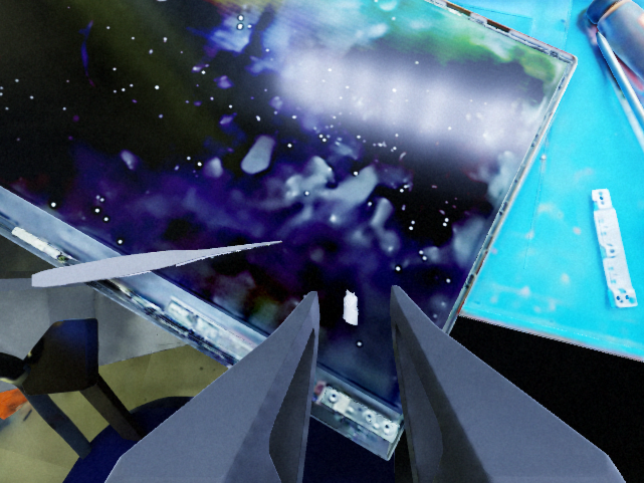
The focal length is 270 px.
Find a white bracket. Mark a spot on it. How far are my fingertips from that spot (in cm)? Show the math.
Where the fingertips would meet: pixel (354, 301), depth ≈ 11.5 cm
White bracket: pixel (613, 259), depth ≈ 13.1 cm
Ahead = object depth − fingertip depth = 13.1 − 11.5 = 1.6 cm
Right of the fingertips ≈ 12.5 cm
Down from the fingertips ≈ -1.6 cm
Distance = √(ahead² + right² + down²) = √(1.6² + 12.5² + (-1.6)²) = 12.7 cm
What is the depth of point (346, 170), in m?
0.133
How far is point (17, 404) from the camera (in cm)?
84.6
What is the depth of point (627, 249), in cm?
13.4
